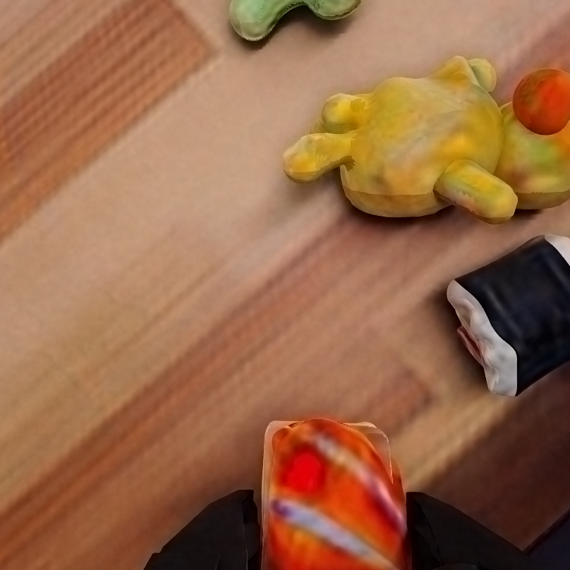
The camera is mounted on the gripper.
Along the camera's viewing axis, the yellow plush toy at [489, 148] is 15.3cm out.
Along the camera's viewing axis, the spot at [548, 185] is 15.5cm out.
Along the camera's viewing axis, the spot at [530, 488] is 17.7cm out.
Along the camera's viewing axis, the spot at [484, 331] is 14.8cm out.
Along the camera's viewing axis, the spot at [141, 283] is 18.1cm out.
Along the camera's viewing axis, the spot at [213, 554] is 9.6cm out.
